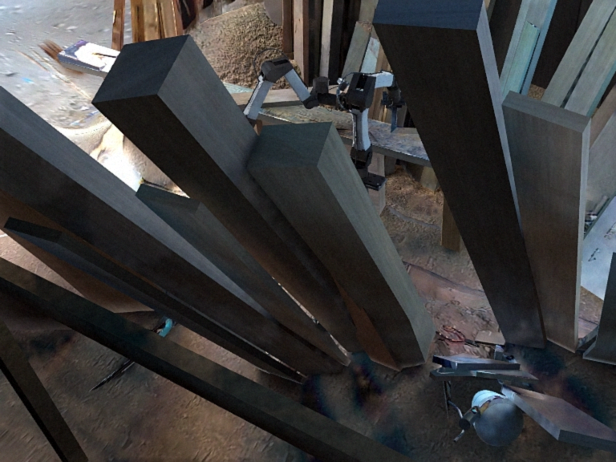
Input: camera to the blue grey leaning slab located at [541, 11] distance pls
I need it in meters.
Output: 2.84 m.
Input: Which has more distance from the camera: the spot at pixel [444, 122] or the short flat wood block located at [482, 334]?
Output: The short flat wood block located at [482, 334].
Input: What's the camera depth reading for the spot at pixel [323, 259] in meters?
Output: 1.87 m.
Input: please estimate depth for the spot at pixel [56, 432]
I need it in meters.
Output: 2.60 m.
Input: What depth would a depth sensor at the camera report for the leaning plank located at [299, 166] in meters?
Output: 1.36 m.
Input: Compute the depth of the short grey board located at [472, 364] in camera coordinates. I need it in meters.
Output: 2.50 m.
